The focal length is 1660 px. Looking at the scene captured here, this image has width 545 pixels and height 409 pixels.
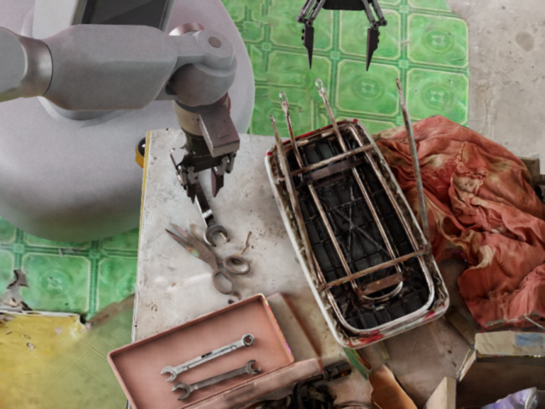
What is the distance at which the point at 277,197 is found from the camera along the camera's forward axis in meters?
2.431

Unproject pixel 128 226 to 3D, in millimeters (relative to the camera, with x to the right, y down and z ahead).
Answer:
(-268, 42, 3096)

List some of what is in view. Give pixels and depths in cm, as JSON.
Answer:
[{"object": "grey open end wrench", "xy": [187, 387], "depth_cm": 233.5}, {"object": "silver combination wrench", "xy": [228, 348], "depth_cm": 236.4}, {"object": "pink tool case", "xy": [150, 351], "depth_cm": 235.6}, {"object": "metal bike rack", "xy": [360, 209], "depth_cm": 242.9}, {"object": "scissors", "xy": [207, 257], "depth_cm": 241.9}]

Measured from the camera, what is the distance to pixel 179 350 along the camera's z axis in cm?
236.1

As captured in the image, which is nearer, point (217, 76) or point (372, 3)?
point (217, 76)

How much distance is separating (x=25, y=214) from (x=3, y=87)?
1073 millimetres

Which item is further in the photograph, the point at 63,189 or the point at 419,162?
the point at 63,189

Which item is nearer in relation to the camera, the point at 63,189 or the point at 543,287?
the point at 543,287

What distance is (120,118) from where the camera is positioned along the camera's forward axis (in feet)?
9.794

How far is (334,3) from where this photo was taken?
2.308 metres

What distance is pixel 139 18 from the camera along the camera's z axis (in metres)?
2.761

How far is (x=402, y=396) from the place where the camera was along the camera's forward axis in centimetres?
236.0

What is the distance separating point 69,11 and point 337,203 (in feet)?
1.810

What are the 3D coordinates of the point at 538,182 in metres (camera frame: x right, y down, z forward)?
(0.405, -0.034, 2.525)

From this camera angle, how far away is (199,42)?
2155mm

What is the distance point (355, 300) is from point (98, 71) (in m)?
0.559

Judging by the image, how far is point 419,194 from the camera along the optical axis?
90.03 inches

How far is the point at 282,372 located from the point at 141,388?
0.225 meters
